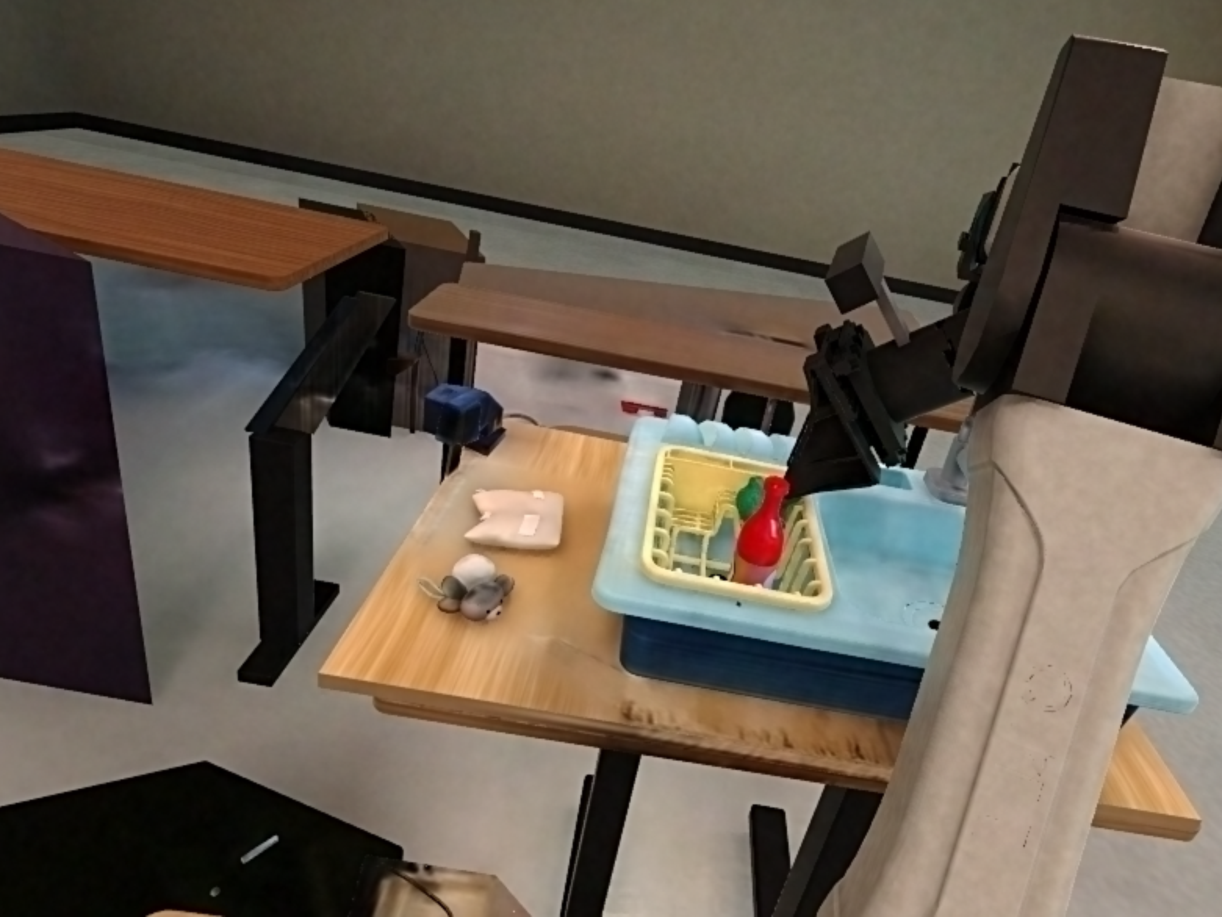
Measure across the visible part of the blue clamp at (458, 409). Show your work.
True size ~ 8.0 cm
Endpoints: (446, 383), (479, 453)
Size in the image = sqrt((479 - 446)**2 + (453 - 383)**2) = 77 px
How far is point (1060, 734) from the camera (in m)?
0.205
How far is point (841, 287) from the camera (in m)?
0.463
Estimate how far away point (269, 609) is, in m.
1.310
